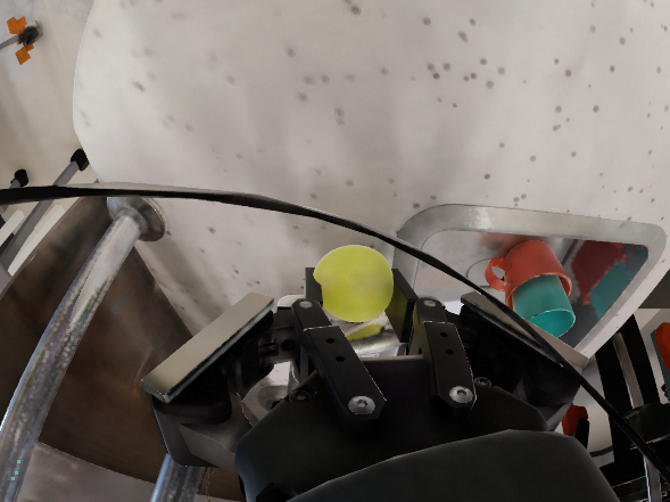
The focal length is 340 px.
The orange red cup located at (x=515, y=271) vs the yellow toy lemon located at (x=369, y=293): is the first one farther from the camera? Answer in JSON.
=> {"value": true}
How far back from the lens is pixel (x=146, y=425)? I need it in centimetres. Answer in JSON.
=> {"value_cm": 21.9}
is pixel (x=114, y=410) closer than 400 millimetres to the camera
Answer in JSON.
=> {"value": true}
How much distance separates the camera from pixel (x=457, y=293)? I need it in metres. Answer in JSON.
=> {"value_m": 0.305}
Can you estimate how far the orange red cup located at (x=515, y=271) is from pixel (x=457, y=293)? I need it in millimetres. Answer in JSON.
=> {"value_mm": 77}
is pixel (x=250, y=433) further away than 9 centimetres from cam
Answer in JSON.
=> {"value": false}
